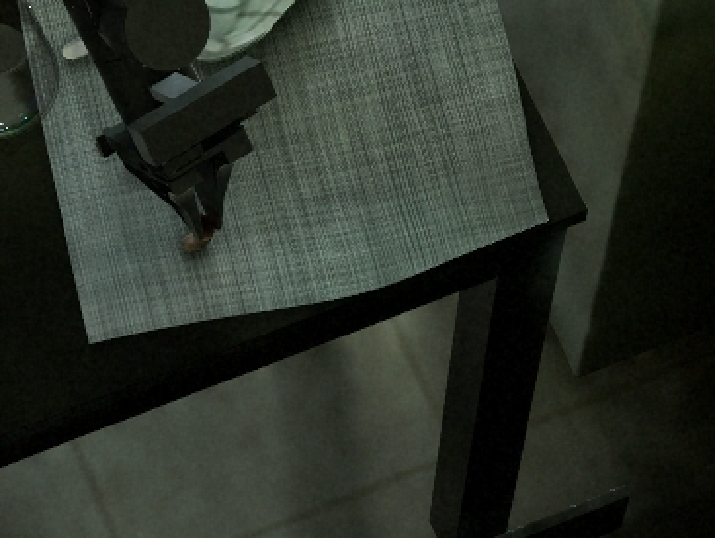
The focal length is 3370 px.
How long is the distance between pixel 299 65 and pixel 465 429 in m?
0.456

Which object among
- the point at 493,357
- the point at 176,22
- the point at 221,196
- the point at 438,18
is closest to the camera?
the point at 176,22

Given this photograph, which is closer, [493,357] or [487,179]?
[487,179]

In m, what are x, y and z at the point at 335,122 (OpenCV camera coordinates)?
(-0.016, -0.102, 2.334)

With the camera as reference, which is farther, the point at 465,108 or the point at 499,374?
the point at 499,374

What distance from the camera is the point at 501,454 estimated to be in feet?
9.026

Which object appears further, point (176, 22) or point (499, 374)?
point (499, 374)

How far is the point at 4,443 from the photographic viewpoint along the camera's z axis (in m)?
2.250

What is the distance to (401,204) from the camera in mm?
2309

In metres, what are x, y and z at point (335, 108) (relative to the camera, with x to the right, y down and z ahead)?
(-0.016, -0.111, 2.338)

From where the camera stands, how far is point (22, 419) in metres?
2.242

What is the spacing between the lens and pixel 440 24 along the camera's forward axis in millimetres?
2364

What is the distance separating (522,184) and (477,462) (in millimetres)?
480

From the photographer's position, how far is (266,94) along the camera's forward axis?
210.3 centimetres

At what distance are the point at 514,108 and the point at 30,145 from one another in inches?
13.25

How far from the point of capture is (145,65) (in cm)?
207.1

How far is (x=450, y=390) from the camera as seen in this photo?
269.7cm

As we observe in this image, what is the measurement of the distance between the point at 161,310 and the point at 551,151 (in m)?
0.293

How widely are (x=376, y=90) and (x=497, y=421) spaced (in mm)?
421

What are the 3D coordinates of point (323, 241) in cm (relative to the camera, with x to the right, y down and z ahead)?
(-2.3, -1.9, 229.7)

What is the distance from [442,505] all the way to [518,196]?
0.652 m

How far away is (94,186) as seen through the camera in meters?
2.310

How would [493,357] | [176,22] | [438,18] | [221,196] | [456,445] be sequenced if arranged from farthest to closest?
1. [456,445]
2. [493,357]
3. [438,18]
4. [221,196]
5. [176,22]
